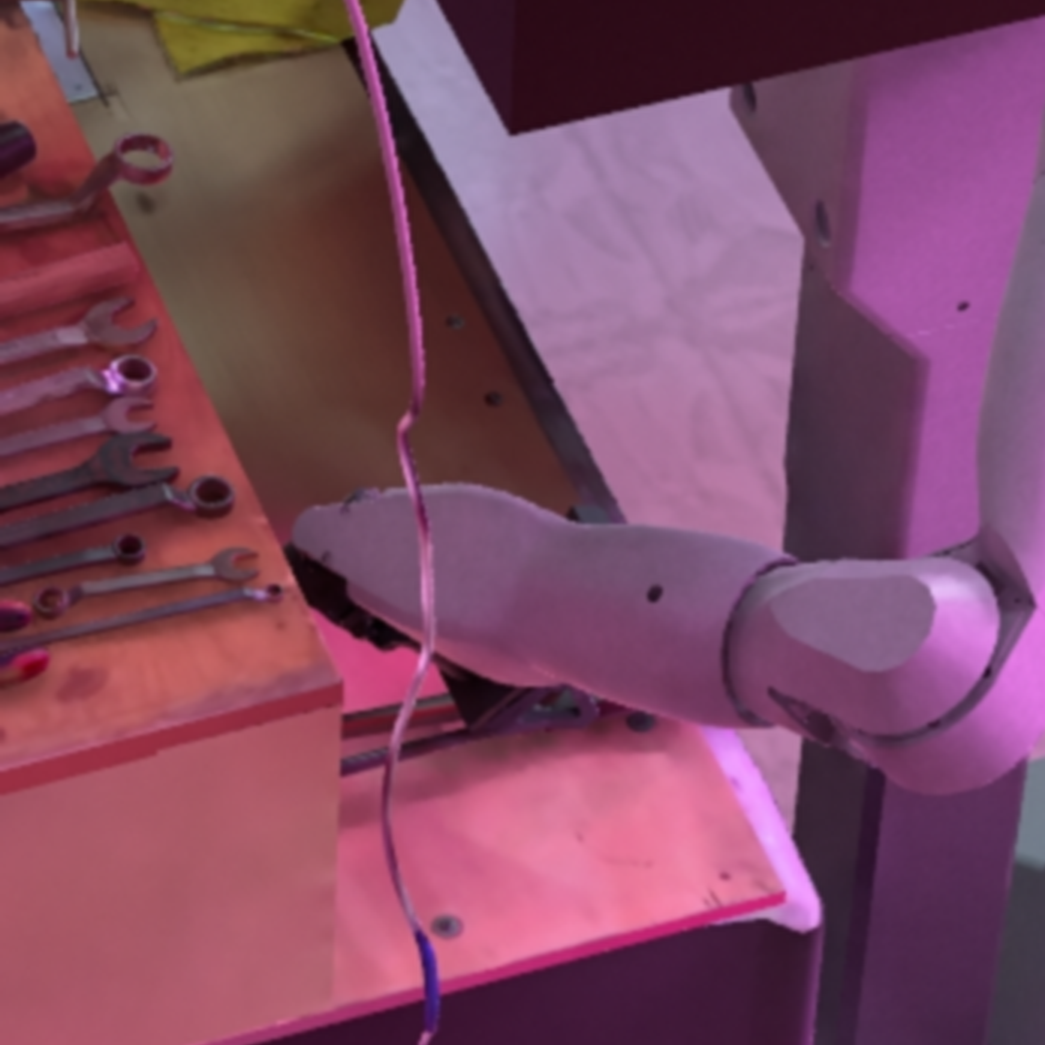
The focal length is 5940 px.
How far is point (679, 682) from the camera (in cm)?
324.1
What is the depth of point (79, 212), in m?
3.525
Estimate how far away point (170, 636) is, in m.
3.306
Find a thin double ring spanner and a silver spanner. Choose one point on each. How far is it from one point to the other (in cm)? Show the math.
Thin double ring spanner: pixel (242, 591), depth ~ 332.0 cm
Silver spanner: pixel (227, 555), depth ~ 334.5 cm
Difference in the image plane ~ 2.3 cm
Depth difference = 334.5 - 332.0 = 2.5 cm
Total distance = sqrt(difference in the image plane**2 + depth difference**2) = sqrt(2.3**2 + 2.5**2) = 3.4 cm
